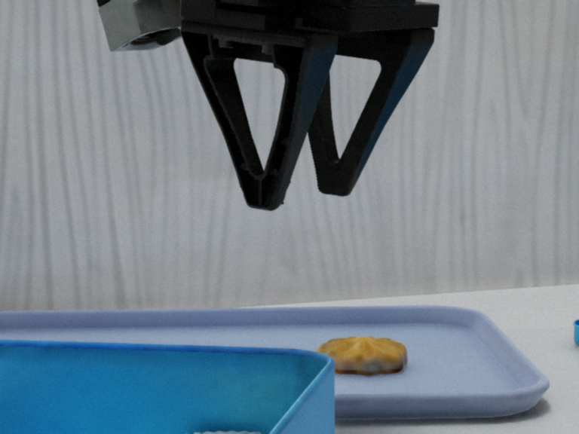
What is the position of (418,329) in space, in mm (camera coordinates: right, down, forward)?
(72, 63, 855)

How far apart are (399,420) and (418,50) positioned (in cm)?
16.0

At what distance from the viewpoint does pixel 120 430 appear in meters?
0.536

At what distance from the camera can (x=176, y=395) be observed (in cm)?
53.1

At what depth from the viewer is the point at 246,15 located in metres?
0.573

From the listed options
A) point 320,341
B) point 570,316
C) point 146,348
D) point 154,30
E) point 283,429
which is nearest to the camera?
point 283,429

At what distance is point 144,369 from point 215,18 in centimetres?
13.9

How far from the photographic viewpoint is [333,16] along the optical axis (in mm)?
574

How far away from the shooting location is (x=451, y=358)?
0.777m

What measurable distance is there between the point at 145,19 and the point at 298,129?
101mm

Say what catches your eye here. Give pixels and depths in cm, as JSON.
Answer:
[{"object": "yellow cookie", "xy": [351, 349], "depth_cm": 74.2}]

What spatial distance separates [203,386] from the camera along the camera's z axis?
52.9cm

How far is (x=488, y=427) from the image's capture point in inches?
25.48

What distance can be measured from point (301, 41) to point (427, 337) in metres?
0.310

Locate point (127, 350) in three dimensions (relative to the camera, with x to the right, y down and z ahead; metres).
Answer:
(-0.056, 0.047, 0.533)

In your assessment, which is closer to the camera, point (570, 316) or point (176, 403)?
point (176, 403)

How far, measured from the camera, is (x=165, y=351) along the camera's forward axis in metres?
0.530

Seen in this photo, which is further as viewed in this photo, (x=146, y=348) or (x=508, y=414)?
(x=508, y=414)
